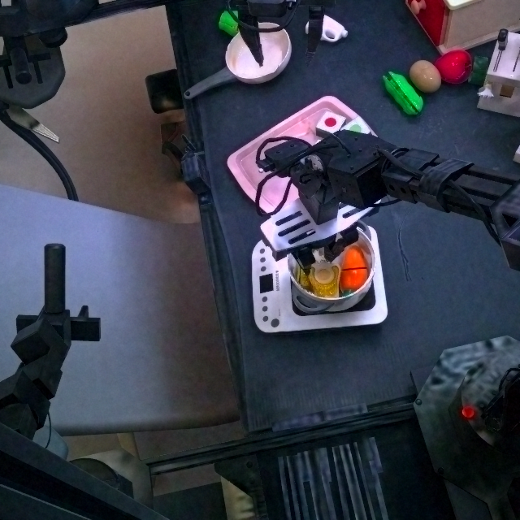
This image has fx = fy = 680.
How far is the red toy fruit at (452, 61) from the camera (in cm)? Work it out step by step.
Real size ≈ 4.4 cm
Edge pixels: (447, 52), (461, 75)
Size in the image = √((461 − 447)² + (75 − 52)²) = 27 px
Depth = focal length × real size ÷ size in the image = 680 × 4.4 ÷ 27 = 110.8 cm
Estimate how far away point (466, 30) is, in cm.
111.8
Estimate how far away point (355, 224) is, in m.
0.842
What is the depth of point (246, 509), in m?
1.042
